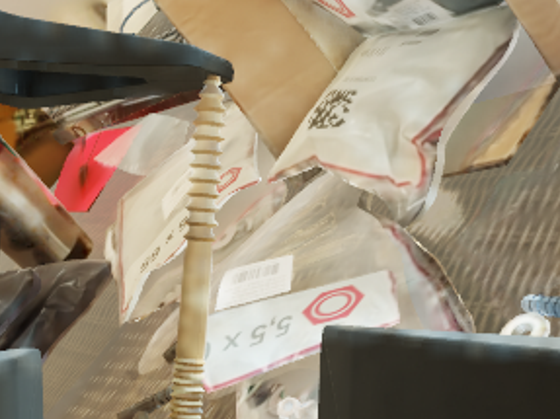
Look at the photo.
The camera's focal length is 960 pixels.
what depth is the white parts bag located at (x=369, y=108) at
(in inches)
~23.3 inches.
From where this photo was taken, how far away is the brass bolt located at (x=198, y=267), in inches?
~6.1 inches.
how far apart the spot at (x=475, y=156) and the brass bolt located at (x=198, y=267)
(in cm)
~45.6 centimeters.
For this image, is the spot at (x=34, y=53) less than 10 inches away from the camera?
Yes.
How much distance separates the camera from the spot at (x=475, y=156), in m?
~0.591 meters.
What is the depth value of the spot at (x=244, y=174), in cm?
~66.5 centimeters.
